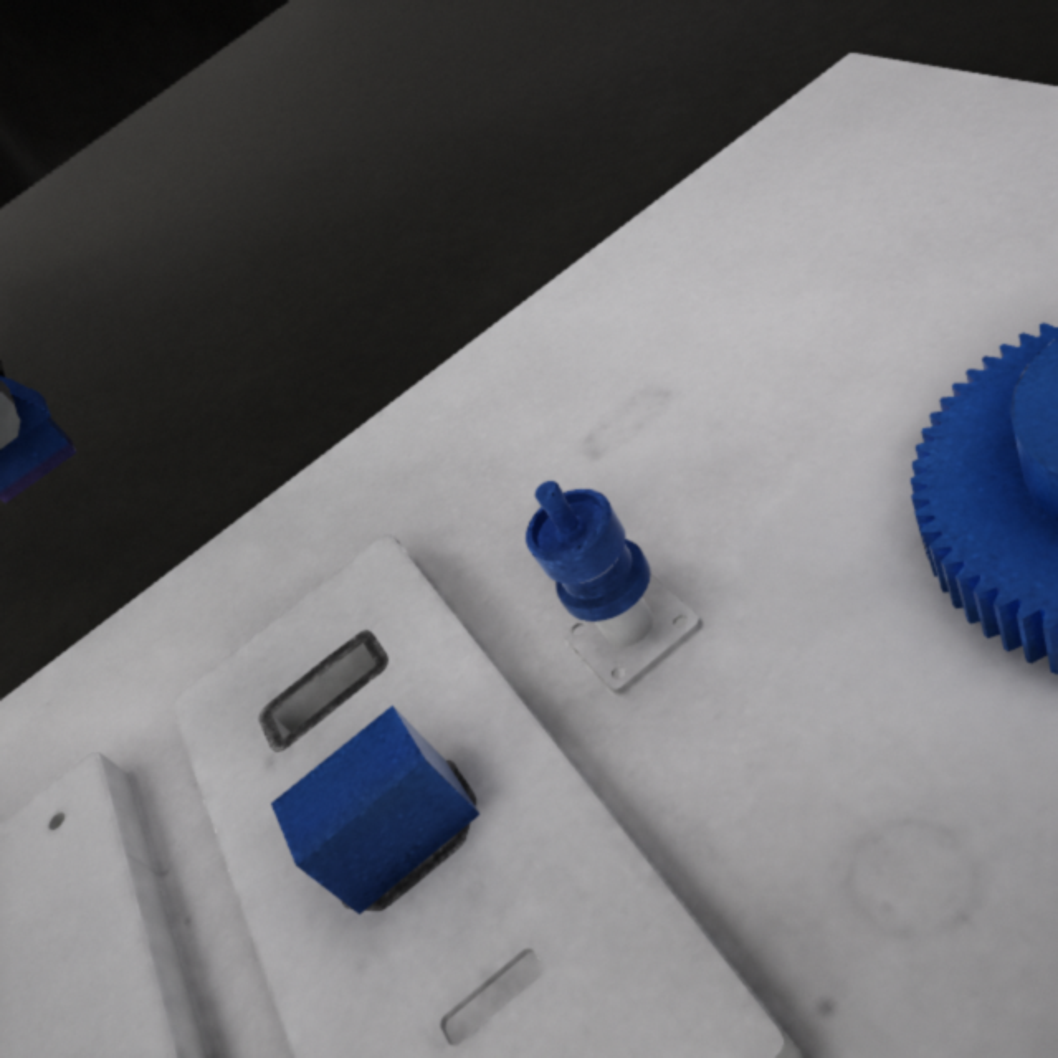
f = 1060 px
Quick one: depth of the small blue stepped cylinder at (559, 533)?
6 in

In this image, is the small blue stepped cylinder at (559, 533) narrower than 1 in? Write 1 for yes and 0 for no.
1

